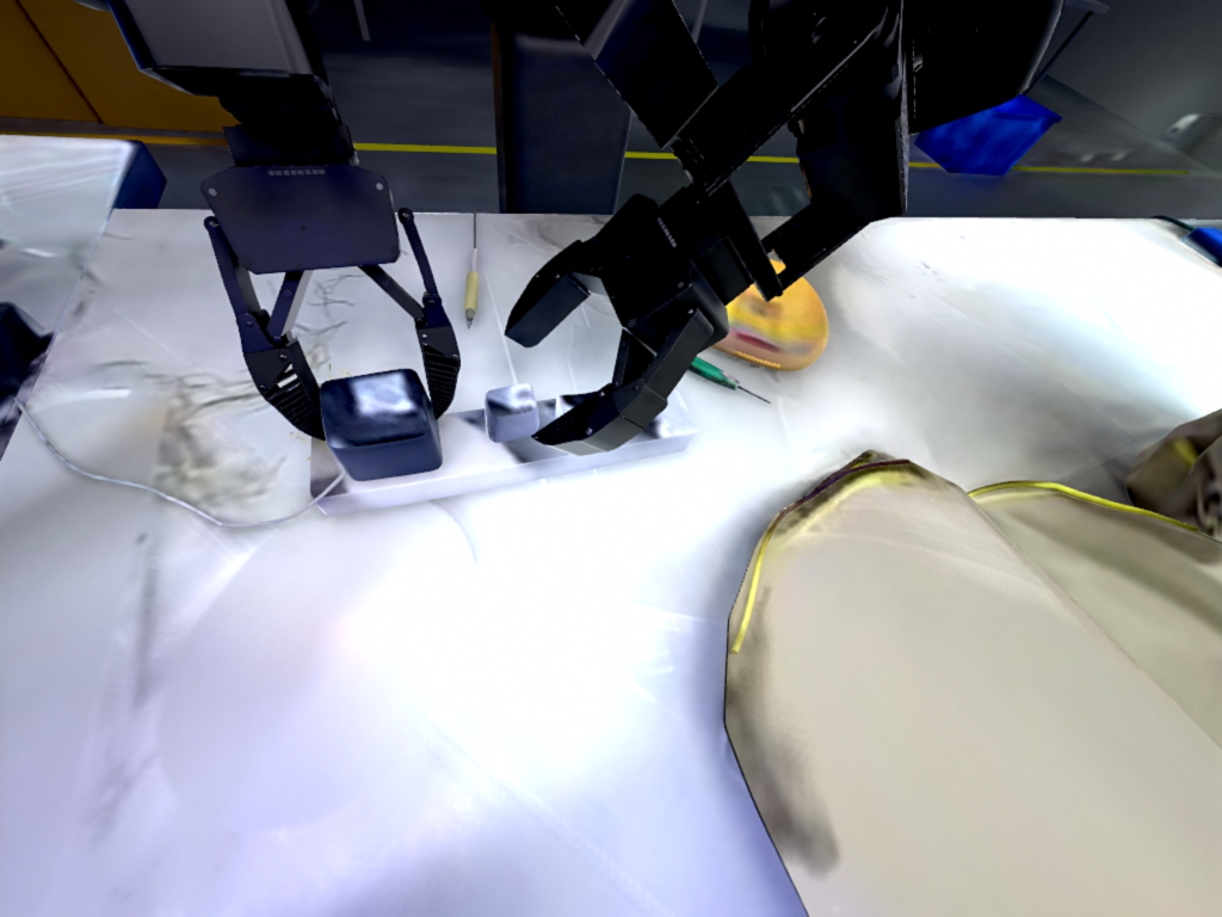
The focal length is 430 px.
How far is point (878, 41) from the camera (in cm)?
16.7
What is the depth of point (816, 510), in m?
0.31
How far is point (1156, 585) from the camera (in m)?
0.34
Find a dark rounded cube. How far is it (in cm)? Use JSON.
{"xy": [395, 443], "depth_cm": 26.6}
